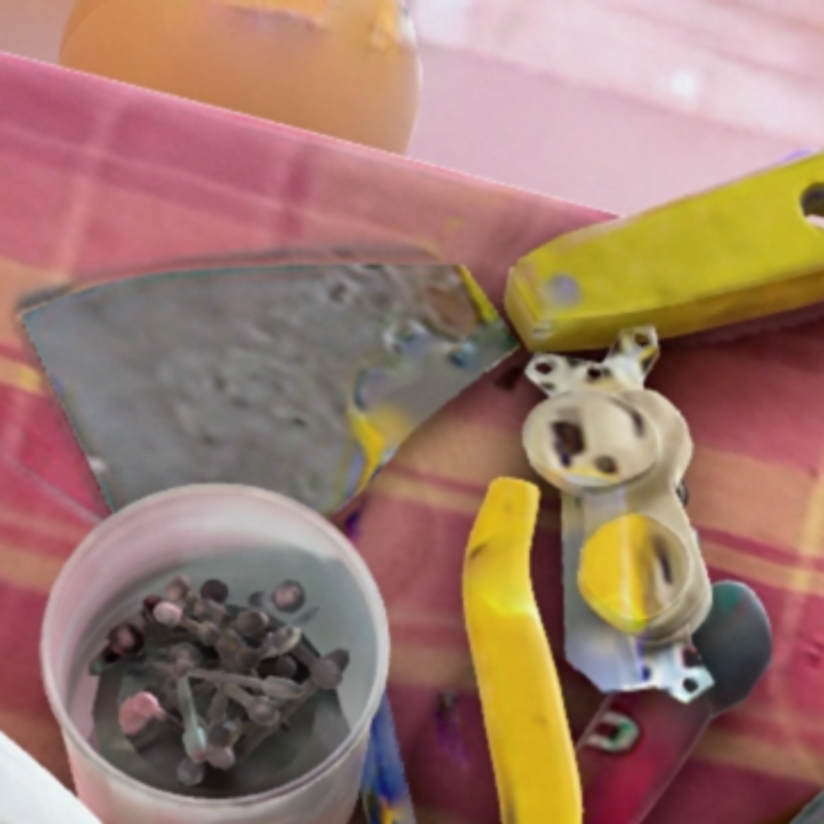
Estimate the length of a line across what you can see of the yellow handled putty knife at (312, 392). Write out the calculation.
Physical size ≈ 8.8 cm
Edge pixels: (55, 392), (458, 392)
Size in pixels = 458 − 55 = 403 px
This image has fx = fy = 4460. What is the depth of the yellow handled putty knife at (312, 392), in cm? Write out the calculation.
Depth = focal length × physical size ÷ size in pixels = 4460 × 8.8 ÷ 403 = 97.4 cm
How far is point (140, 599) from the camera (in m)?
0.91
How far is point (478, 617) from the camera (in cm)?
92.6
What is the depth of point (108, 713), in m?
0.90
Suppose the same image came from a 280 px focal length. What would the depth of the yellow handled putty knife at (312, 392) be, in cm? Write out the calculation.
Depth = focal length × physical size ÷ size in pixels = 280 × 8.8 ÷ 403 = 6.1 cm
